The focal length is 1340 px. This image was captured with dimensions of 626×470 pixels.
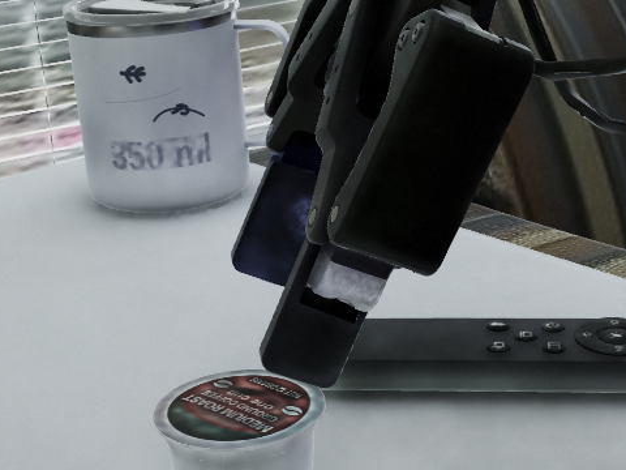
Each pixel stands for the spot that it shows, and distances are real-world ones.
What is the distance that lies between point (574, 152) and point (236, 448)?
583mm

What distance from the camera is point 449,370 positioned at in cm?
48.2

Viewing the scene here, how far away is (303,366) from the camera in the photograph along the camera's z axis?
0.349 meters

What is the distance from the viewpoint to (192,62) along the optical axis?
682 mm

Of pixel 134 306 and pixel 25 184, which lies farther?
pixel 25 184

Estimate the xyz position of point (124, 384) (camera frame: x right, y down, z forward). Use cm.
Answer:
(-7.2, 5.7, 51.4)

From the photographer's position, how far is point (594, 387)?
47.7 centimetres

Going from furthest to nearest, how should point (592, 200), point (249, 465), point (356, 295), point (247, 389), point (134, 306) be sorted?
1. point (592, 200)
2. point (134, 306)
3. point (247, 389)
4. point (249, 465)
5. point (356, 295)

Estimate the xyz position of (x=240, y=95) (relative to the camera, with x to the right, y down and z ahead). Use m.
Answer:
(-0.039, -0.074, 0.717)

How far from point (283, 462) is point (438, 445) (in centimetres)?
9.3

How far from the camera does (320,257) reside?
33.7cm

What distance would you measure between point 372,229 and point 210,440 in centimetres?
9.4

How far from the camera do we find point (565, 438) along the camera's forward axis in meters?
0.454

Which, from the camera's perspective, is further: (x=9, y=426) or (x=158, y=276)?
(x=158, y=276)

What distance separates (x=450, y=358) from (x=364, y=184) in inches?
7.41

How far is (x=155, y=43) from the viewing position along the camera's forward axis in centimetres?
67.2

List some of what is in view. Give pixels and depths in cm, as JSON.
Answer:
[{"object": "white mug", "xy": [191, 103], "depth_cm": 68.7}]

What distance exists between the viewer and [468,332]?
1.651 feet
